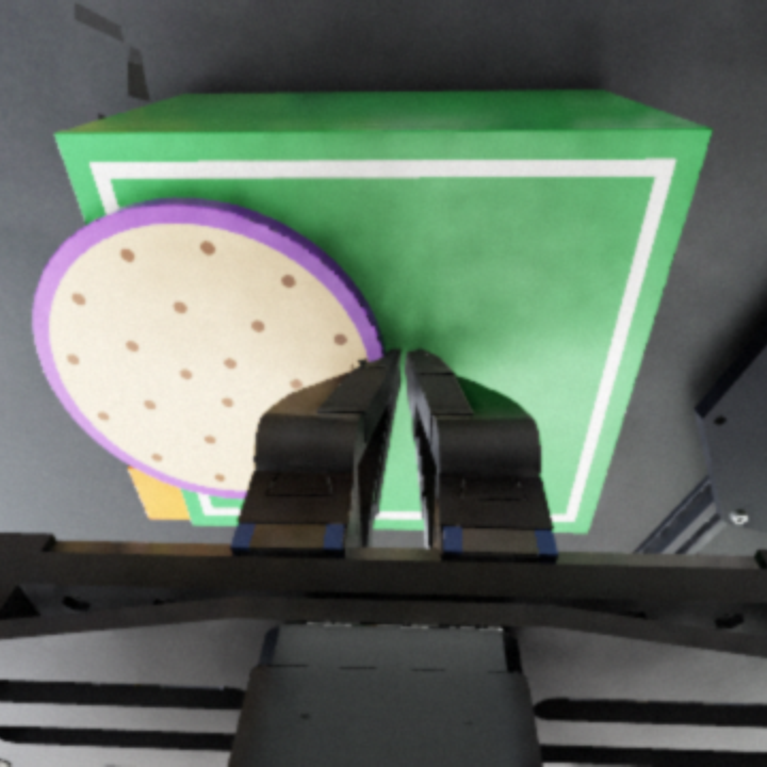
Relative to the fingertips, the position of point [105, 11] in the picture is higher.
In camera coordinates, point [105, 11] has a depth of 19.0 cm.
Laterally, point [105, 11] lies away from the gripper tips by 11.3 cm left.
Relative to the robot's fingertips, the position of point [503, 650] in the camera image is lower.
